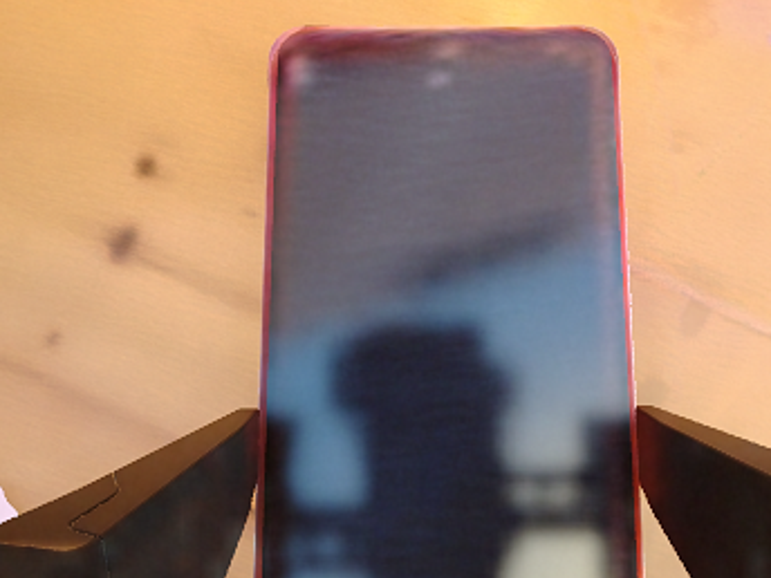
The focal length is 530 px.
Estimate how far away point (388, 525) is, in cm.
10.3
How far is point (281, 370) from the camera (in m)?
0.107
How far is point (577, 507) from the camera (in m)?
0.104
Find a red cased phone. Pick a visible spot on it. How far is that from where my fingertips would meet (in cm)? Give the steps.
Where the fingertips would meet: pixel (437, 432), depth ≈ 11.2 cm
Red cased phone: pixel (471, 169), depth ≈ 11.2 cm
Ahead = object depth − fingertip depth = 11.2 − 11.2 = 0.0 cm
Right of the fingertips ≈ 0.7 cm
Down from the fingertips ≈ -5.5 cm
Straight-line distance = √(ahead² + right² + down²) = √(0.0² + 0.7² + (-5.5)²) = 5.5 cm
